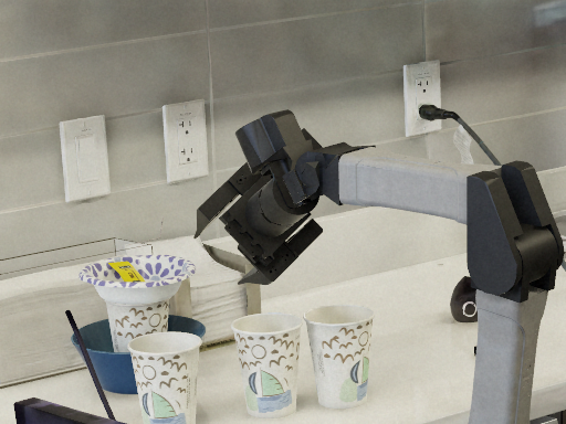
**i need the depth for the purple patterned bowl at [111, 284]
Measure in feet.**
The distance from the camera to the purple patterned bowl at [111, 284] is 7.7 feet.

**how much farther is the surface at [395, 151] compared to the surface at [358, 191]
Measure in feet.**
The depth of the surface at [395, 151] exceeds that of the surface at [358, 191] by 2.9 feet.

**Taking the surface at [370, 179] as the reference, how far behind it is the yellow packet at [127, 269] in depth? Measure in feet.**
How much farther the yellow packet at [127, 269] is than the surface at [370, 179] from the camera: 1.3 feet.

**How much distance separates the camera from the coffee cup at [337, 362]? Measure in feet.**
The scene depth at the coffee cup at [337, 362] is 7.5 feet.

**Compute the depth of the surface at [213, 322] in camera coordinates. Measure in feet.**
The distance from the camera to the surface at [213, 322] is 8.4 feet.

